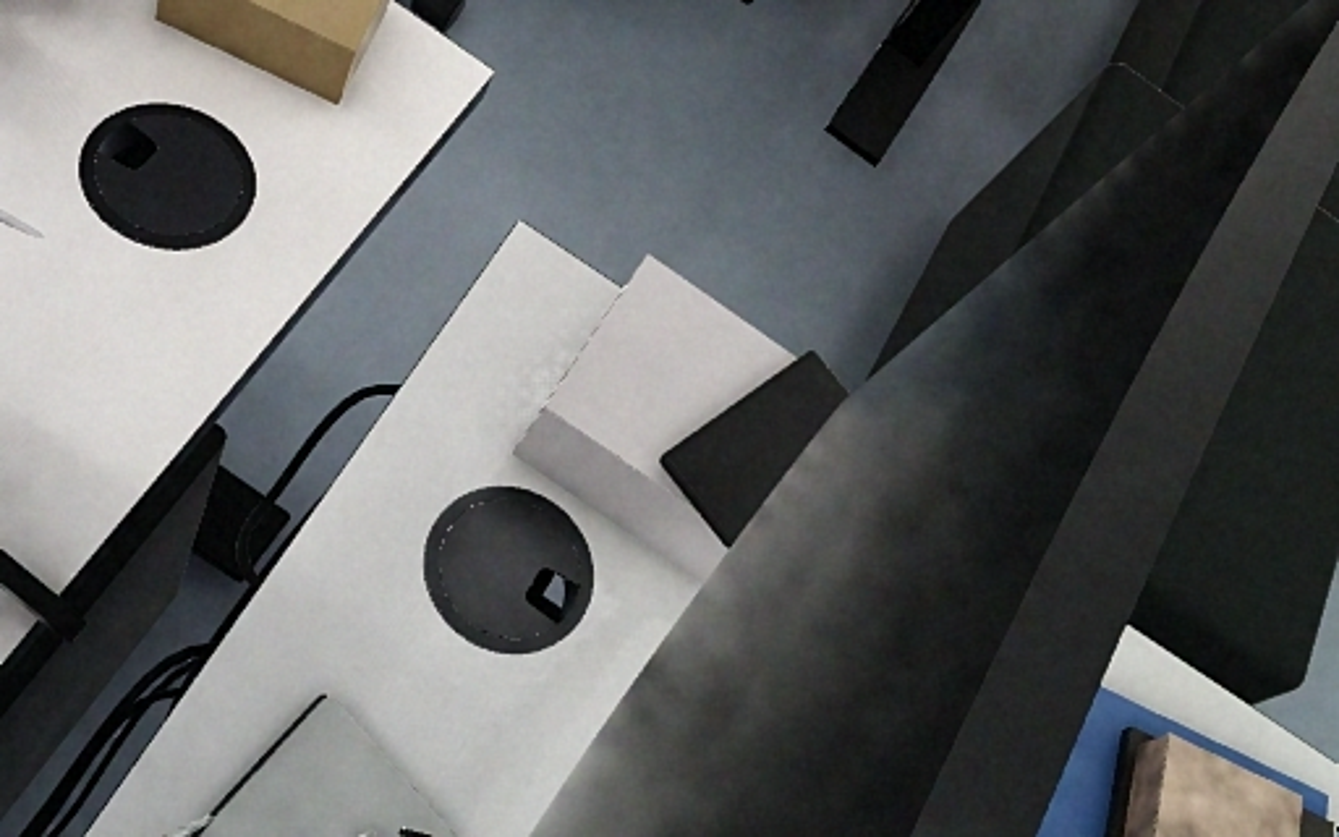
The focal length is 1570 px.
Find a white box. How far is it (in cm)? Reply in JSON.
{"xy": [686, 338], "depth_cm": 83.6}
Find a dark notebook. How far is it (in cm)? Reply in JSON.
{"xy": [1131, 751], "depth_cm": 88.8}
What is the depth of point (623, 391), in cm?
80.9
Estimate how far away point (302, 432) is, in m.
1.650
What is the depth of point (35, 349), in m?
0.778
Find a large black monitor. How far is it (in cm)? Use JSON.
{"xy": [932, 563], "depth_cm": 35.4}
